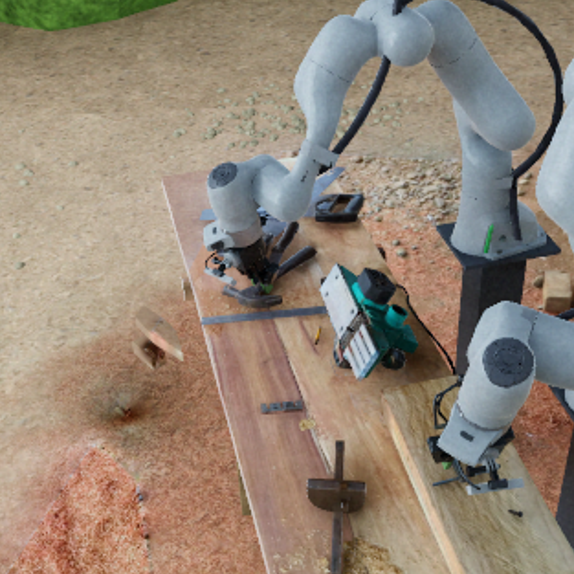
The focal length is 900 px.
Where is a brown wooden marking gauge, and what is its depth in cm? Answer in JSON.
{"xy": [323, 497], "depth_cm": 156.1}
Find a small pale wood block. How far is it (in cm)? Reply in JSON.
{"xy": [558, 279], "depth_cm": 318.0}
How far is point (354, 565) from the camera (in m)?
1.483
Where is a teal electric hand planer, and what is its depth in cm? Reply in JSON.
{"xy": [380, 325], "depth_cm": 179.9}
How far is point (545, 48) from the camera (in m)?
1.904
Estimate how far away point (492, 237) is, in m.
2.132
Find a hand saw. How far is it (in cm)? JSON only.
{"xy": [327, 202], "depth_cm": 240.6}
